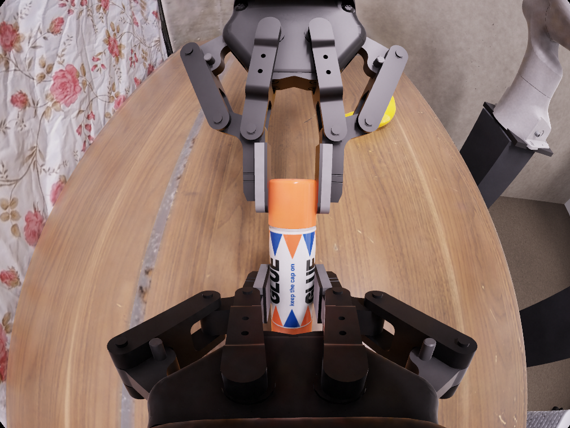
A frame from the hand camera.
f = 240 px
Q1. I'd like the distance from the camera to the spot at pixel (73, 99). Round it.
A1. about 32 cm

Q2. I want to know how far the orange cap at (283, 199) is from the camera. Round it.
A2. about 12 cm

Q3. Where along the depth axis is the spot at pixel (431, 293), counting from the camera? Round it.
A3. about 22 cm

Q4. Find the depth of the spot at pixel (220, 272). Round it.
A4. about 25 cm

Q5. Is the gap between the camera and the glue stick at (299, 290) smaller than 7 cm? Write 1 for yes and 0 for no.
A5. 0

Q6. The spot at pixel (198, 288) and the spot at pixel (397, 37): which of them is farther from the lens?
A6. the spot at pixel (397, 37)

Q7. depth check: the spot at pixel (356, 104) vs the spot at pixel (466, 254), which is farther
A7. the spot at pixel (356, 104)

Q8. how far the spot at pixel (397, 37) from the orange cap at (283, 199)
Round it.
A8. about 97 cm

